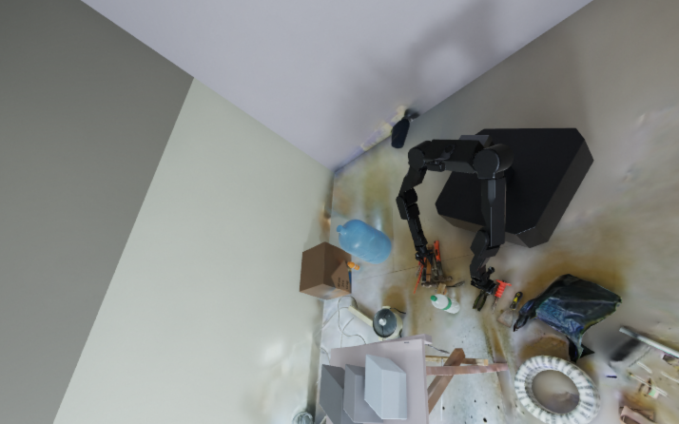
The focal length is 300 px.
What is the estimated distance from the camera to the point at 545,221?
168.1 cm

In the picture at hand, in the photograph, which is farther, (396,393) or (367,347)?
(367,347)

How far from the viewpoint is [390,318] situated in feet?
6.877

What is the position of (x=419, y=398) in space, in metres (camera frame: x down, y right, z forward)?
(0.676, 0.285, 1.071)

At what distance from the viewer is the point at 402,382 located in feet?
3.643

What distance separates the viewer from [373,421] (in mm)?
1075

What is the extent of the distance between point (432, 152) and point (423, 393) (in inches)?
44.58

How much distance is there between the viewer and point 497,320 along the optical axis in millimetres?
1767

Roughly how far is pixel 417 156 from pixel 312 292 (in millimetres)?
1454

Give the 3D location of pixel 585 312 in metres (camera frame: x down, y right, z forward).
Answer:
(0.460, 1.087, 1.455)

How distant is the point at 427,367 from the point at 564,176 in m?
1.186

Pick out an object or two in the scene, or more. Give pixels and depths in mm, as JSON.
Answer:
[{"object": "large blue water jug", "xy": [356, 240], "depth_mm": 2290}, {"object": "brown carton", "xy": [330, 262], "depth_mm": 2564}, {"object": "white pipe", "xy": [658, 345], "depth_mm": 1343}, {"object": "black plastic bag", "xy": [581, 308], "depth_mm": 1467}]

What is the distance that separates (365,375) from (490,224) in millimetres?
910

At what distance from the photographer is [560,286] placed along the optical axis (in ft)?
5.096

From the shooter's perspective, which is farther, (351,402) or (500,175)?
(500,175)

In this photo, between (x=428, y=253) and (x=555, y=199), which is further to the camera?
(x=428, y=253)

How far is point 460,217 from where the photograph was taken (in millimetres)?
1941

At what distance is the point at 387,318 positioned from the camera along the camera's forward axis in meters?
2.107
